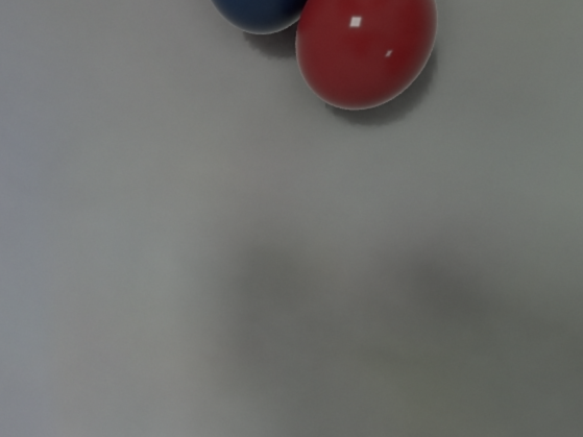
From this vantage point, how far off is the red ball at (356, 18), in millimetres? Reply in plain English.

Somewhere near 74 mm.

Estimate how far from the lens the point at (301, 32) is. (in millimetres) Reply in plain English.

That's 84 mm.

Estimate the true distance between the red ball at (356, 18) and the point at (424, 29). (in millimetres) Reply in plain English.

~17 mm

How far is the point at (319, 31) from where the picture was taken, in millimetres? Reply in plain English.

About 78 mm.

